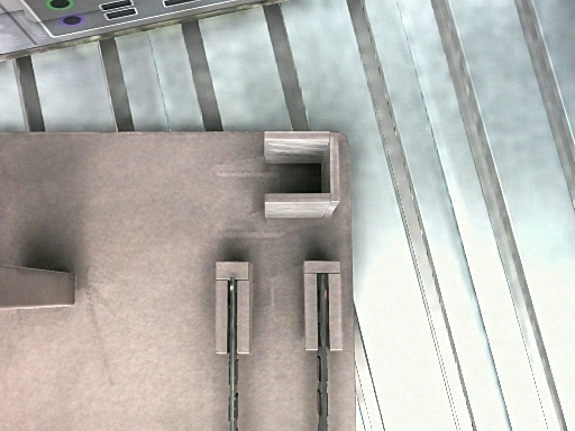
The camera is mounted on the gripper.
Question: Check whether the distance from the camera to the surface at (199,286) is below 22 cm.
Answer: no

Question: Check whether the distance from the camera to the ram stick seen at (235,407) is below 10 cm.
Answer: no

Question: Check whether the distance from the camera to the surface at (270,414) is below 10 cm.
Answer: no

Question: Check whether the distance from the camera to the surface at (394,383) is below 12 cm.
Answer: no

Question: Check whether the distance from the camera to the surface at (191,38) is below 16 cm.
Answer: no

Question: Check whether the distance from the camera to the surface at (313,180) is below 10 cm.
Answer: no

